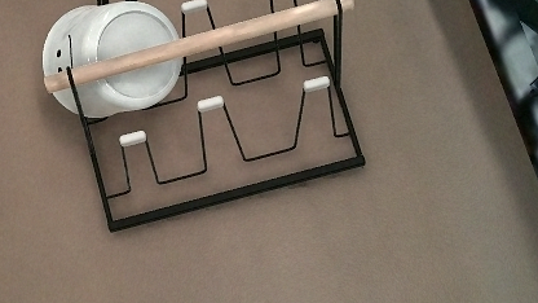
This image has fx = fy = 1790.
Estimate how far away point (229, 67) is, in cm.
159.6
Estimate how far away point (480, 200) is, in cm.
153.4
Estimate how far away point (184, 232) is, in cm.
154.4
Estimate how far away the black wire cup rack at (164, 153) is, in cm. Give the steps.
Real span ~ 23.2 cm
Opposite edges: (85, 134), (341, 65)
Span in pixels = sqrt((341 - 85)**2 + (134 - 65)**2) = 265 px
Depth = focal length * real span / span in pixels = 1790 * 23.2 / 265 = 156.7 cm
